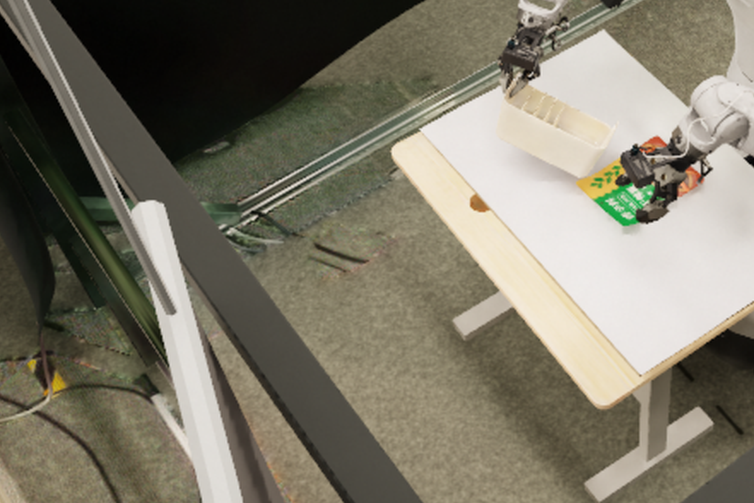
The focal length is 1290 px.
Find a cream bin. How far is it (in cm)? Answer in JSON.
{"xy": [518, 115], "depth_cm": 259.6}
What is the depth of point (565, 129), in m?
2.740
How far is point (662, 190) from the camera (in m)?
2.331
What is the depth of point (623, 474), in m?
3.027
